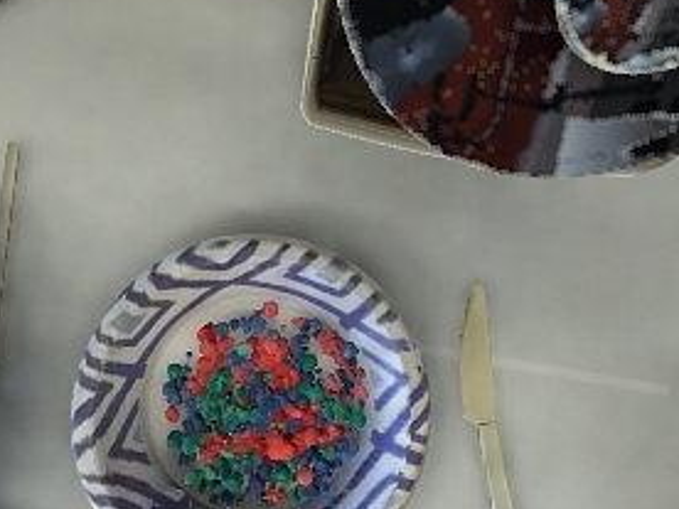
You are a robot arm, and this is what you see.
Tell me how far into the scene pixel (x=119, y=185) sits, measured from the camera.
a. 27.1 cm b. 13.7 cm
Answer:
a
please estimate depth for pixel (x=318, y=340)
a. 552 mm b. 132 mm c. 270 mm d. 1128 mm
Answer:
c
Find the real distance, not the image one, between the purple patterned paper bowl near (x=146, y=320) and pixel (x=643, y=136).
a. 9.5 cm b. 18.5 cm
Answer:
b
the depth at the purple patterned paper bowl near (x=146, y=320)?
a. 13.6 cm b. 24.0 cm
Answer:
b
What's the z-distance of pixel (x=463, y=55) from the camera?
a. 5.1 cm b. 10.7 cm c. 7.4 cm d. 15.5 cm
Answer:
d
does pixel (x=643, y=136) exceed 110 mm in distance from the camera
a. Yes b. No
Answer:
a
